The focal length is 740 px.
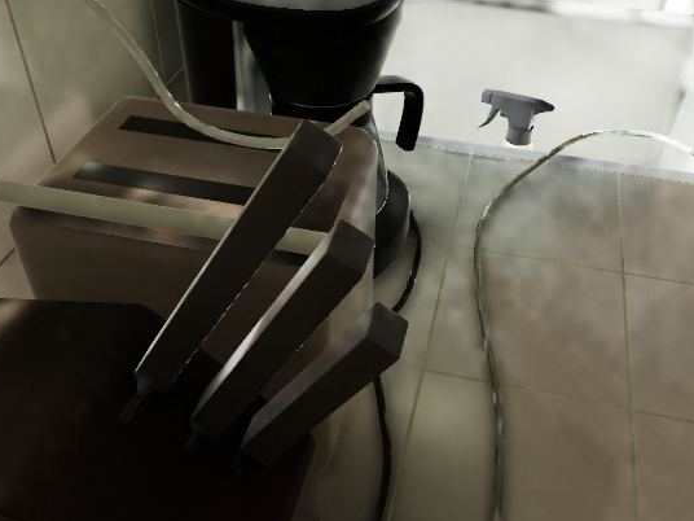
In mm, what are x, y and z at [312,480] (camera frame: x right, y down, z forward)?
(-16, 104, 350)

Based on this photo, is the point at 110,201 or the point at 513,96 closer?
the point at 110,201

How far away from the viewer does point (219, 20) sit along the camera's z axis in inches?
19.88

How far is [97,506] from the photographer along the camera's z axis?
10.27 inches

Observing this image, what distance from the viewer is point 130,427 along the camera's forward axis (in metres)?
0.28

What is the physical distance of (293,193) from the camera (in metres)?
0.20

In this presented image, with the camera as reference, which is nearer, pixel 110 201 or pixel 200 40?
pixel 110 201

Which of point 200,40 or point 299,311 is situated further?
point 200,40

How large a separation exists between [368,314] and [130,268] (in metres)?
0.19

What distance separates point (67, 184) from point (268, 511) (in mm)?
219

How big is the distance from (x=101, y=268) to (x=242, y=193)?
0.09 meters

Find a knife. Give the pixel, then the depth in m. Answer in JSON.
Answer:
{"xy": [383, 344], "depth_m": 0.238}

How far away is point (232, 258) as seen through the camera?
227 millimetres

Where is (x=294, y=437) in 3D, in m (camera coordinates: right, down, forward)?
(-0.020, 0.067, 0.281)

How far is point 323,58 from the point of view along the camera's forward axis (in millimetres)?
518

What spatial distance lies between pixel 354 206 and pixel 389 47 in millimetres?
183

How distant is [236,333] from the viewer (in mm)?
407

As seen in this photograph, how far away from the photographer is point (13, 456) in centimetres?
25.8

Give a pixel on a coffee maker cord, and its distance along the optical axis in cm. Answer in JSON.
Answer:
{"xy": [382, 495], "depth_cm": 48.1}
